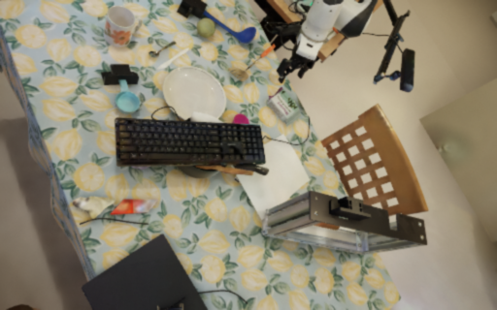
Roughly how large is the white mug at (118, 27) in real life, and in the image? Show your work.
Real size ≈ 12.3 cm
Opposite edges: (108, 43), (129, 10)
Size in pixels = √((129 − 108)² + (43 − 10)²) = 39 px
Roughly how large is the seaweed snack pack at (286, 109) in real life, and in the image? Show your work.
Real size ≈ 12.4 cm
Opposite edges: (274, 95), (295, 120)
Size in pixels = √((295 − 274)² + (120 − 95)²) = 33 px
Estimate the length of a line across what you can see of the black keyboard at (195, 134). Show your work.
Real size ≈ 43.9 cm
Opposite edges: (115, 136), (261, 134)
Size in pixels = √((261 − 115)² + (136 − 134)²) = 146 px
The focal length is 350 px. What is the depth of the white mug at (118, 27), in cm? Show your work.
Distance = focal length × real size ÷ size in pixels = 350 × 12.3 ÷ 39 = 110.4 cm
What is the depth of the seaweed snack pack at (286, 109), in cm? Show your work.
Distance = focal length × real size ÷ size in pixels = 350 × 12.4 ÷ 33 = 131.5 cm
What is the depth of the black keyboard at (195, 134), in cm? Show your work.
Distance = focal length × real size ÷ size in pixels = 350 × 43.9 ÷ 146 = 105.2 cm
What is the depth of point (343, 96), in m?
2.724
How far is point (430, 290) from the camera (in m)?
2.390
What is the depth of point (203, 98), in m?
1.189
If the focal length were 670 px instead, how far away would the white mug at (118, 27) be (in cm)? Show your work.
Distance = focal length × real size ÷ size in pixels = 670 × 12.3 ÷ 39 = 211.3 cm
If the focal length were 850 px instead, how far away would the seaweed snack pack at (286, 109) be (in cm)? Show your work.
Distance = focal length × real size ÷ size in pixels = 850 × 12.4 ÷ 33 = 319.4 cm
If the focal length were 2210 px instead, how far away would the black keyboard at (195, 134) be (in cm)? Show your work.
Distance = focal length × real size ÷ size in pixels = 2210 × 43.9 ÷ 146 = 664.5 cm
